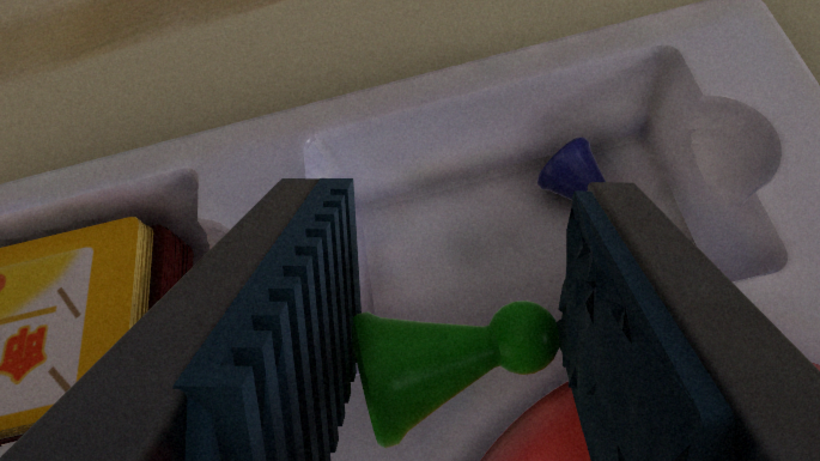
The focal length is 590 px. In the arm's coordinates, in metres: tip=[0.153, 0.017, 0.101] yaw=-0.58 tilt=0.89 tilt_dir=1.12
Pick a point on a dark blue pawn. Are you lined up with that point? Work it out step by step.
Dark blue pawn: at (570, 168)
Spot straight below the gripper: (489, 356)
Offset right in the picture ≈ 0.020 m
Offset up in the picture ≈ 0.050 m
Picture right, in the arm's axes = (cos(yaw), sin(yaw)) = (cos(-0.58), sin(-0.58)) = (0.836, -0.548)
Picture up, in the arm's axes = (-sin(yaw), cos(yaw)) = (0.548, 0.836)
Move = offset right × picture right + offset up × picture up = 0.020 × (0.836, -0.548) + 0.050 × (0.548, 0.836) = (0.044, 0.031) m
Target = tip + move = (0.153, 0.017) + (0.044, 0.031) = (0.197, 0.048) m
Distance to move = √(0.044² + 0.031²) = 0.054 m
Lined up (within 0.02 m)? 0.054 ≥ 0.02, so no
